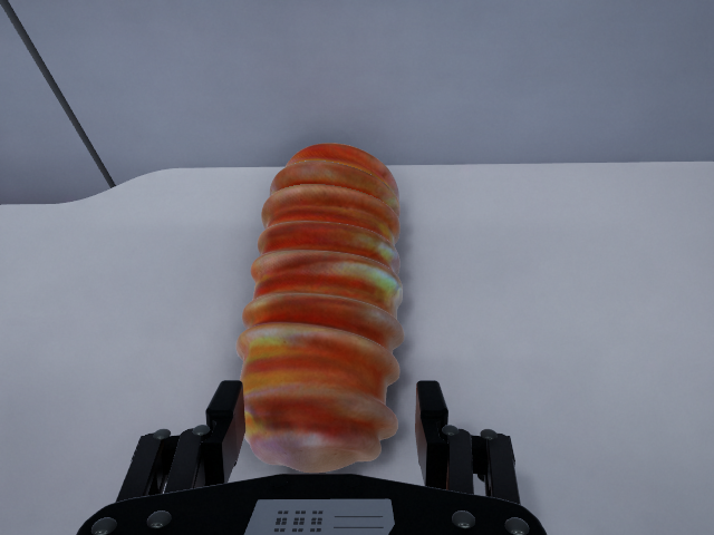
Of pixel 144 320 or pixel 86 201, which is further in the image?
pixel 86 201

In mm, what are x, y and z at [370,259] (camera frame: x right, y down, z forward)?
(6, -3, 238)

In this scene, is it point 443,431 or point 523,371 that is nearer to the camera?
point 443,431

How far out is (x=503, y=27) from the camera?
244 millimetres

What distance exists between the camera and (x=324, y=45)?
253 mm

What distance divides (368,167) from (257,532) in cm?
18.6

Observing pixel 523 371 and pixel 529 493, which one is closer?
pixel 529 493

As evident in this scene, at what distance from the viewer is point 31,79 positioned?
271 mm

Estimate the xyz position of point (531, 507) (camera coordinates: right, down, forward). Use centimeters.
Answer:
(6.7, 9.2, 21.9)

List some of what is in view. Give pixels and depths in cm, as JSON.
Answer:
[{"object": "orange ridged bread roll", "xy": [297, 340], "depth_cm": 21.5}]

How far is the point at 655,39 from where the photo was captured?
24.9 centimetres

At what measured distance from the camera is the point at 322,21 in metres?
0.24

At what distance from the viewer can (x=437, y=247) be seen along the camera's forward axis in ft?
0.93

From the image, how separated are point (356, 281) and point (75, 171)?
0.636 feet

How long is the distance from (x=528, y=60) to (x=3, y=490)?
28.7 centimetres

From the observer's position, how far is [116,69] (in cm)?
26.5

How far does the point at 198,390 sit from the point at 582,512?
163mm

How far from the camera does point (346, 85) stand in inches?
10.67
